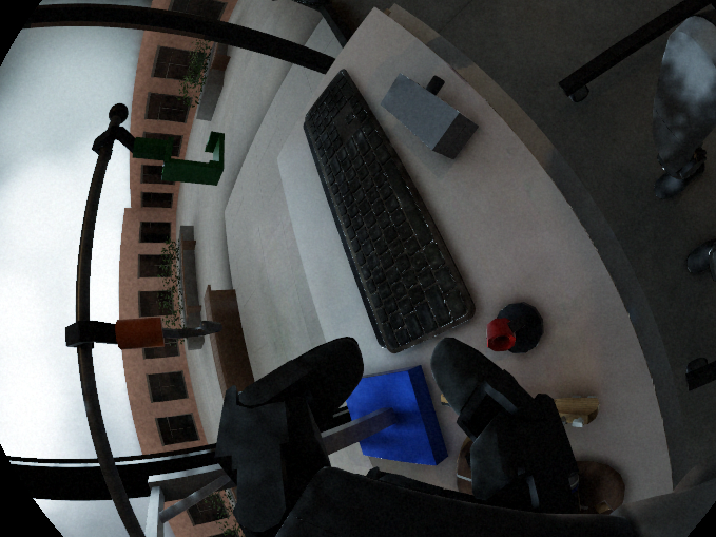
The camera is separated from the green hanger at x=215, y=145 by 17.1 centimeters.
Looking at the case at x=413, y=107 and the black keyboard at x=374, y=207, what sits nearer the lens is the case.
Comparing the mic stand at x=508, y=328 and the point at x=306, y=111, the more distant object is the point at x=306, y=111.
